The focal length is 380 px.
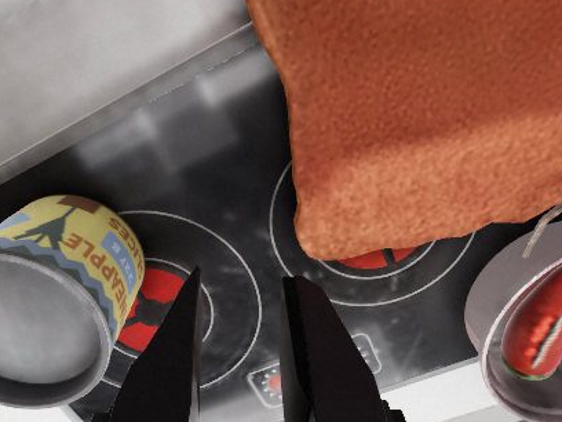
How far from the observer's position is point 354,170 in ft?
0.51

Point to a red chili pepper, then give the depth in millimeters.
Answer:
(558,317), 160 millimeters

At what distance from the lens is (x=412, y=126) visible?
0.15 meters

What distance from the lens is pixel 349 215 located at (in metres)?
0.16

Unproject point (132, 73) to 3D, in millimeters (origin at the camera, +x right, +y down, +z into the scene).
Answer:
(-59, -54, 147)

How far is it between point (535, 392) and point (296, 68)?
18.7cm

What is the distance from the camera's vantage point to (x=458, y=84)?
146mm

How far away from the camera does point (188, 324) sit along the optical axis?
0.08m

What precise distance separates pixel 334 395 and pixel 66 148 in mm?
137

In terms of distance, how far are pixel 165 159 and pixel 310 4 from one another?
0.08 meters

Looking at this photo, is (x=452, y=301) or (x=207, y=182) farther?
(x=452, y=301)

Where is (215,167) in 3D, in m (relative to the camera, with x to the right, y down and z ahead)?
(-0.028, -0.018, 0.157)

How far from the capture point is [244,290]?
180 mm

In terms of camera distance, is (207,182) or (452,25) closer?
(452,25)

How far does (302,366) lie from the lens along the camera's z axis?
76mm

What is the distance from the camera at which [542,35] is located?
0.469 feet

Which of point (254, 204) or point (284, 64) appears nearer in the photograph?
point (284, 64)

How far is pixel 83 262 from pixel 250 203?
71 millimetres

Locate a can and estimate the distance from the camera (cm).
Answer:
[59, 338], 12.5 cm
